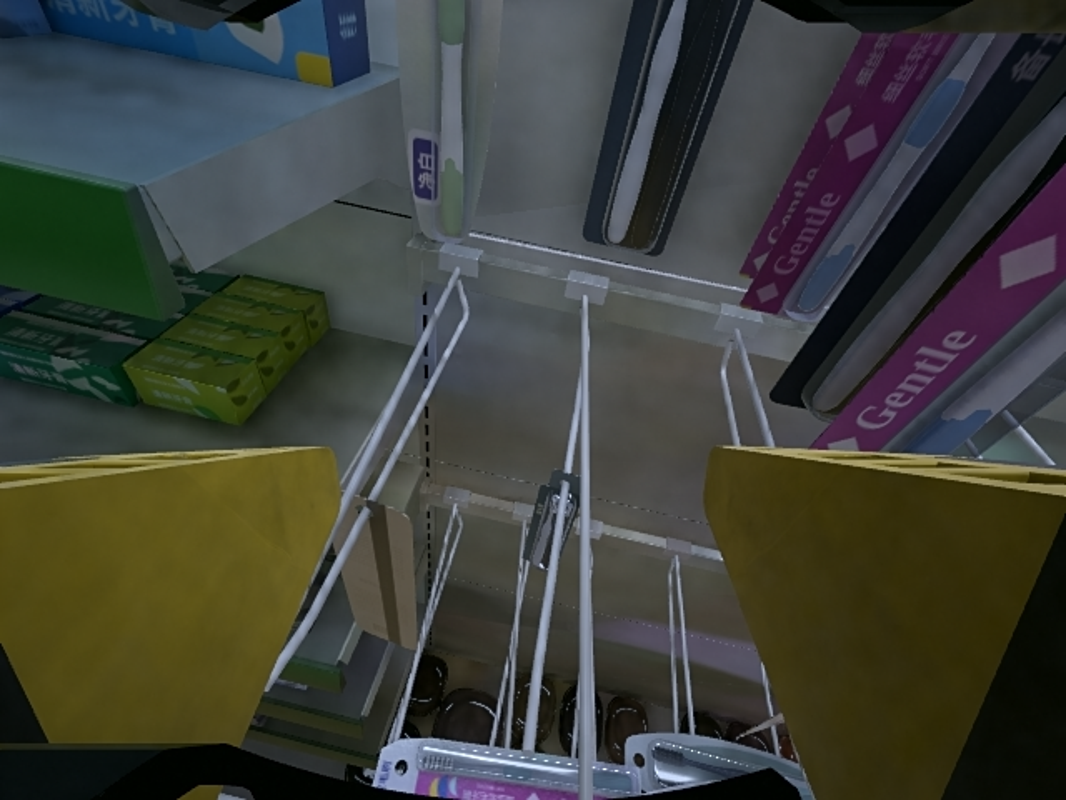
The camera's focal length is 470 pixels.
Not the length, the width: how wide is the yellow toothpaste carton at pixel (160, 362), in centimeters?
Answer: 5.1 cm wide.
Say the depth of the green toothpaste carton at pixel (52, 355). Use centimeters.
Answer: Roughly 33.4 cm.
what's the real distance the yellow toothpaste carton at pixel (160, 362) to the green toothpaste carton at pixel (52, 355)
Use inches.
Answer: Somewhere around 2.8 in.
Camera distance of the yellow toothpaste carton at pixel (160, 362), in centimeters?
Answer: The depth is 34.4 cm.
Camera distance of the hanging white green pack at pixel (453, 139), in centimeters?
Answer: Roughly 23.4 cm from the viewpoint.
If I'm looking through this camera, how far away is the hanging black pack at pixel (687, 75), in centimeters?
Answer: 23.7 cm.
